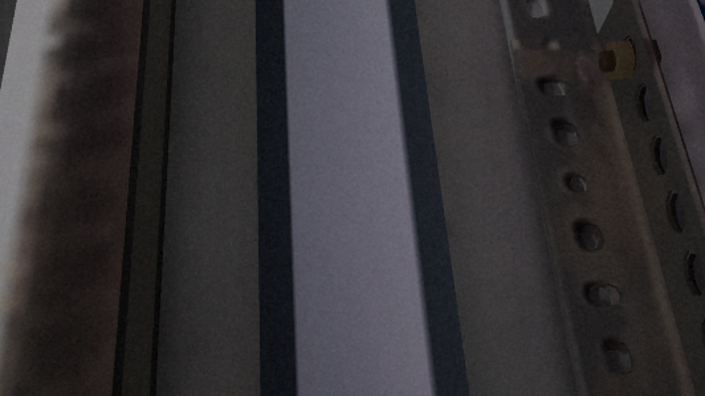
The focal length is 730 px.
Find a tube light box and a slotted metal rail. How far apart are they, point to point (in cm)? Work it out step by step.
Tube light box: pixel (378, 268), depth ≈ 19.7 cm
Slotted metal rail: pixel (610, 115), depth ≈ 26.2 cm
Difference in the image plane ≈ 9.8 cm
Depth difference = 26.2 - 19.7 = 6.5 cm
Distance = √(difference in the image plane² + depth difference²) = √(9.8² + 6.5²) = 11.8 cm
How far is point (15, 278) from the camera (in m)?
0.194
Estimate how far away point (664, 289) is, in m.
0.231
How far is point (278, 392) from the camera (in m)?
0.182
